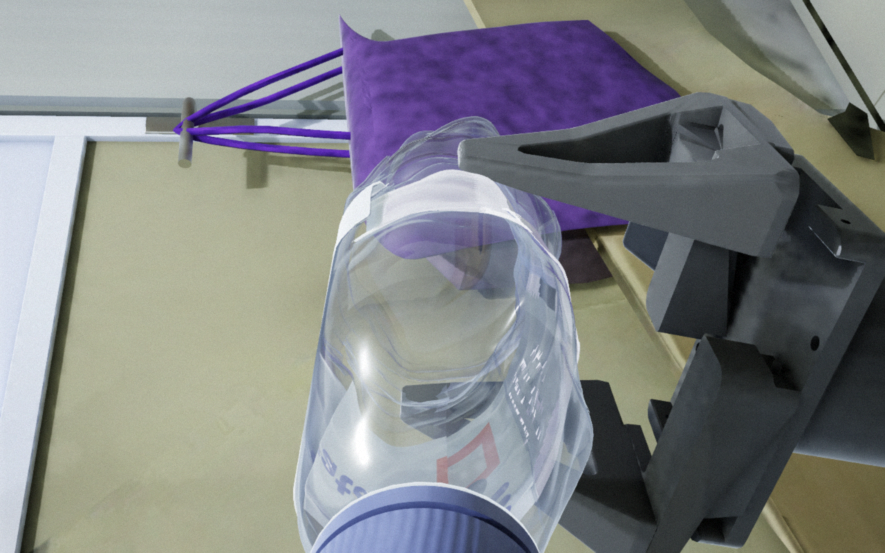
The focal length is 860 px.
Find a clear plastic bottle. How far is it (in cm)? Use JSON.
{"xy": [444, 242], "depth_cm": 14.0}
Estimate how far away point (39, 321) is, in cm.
94.1
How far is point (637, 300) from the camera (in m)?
0.935
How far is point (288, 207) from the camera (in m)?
1.101
